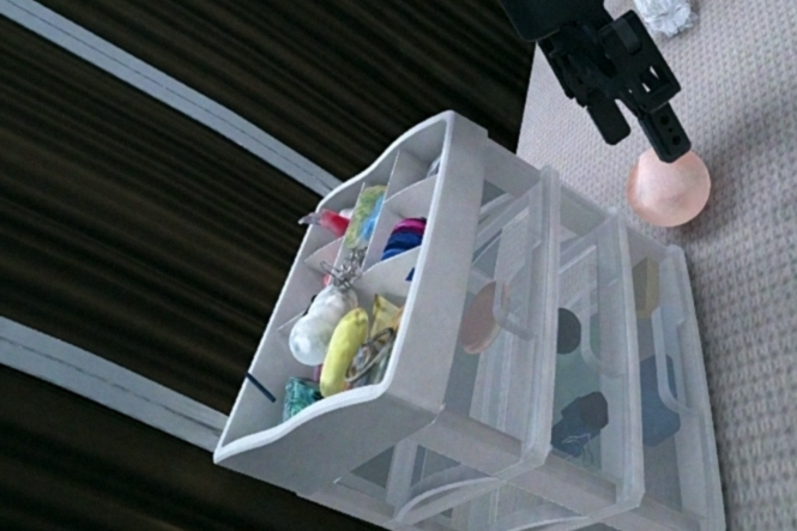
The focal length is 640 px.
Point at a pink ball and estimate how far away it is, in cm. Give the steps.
Location: (680, 180)
Edge pixels: (627, 185), (709, 190)
Size in pixels = √((709 - 627)² + (190 - 185)²) = 82 px
True size ≈ 6.0 cm
Depth = focal length · true size / size in pixels = 640 · 6.0 / 82 = 46.8 cm
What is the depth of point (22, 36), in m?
1.017
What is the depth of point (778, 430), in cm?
34.7
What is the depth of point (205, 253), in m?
1.002
